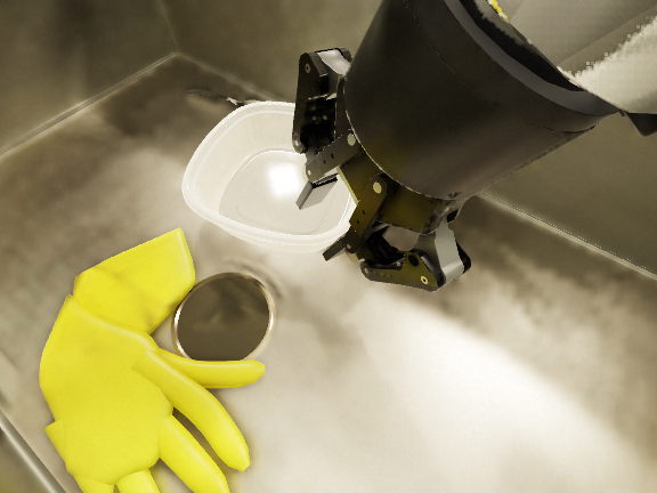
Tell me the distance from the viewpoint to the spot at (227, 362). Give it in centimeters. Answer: 23.2
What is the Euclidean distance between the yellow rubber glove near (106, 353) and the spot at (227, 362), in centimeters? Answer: 9.0
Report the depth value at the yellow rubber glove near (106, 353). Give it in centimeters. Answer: 22.2
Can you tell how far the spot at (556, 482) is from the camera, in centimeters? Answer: 20.8
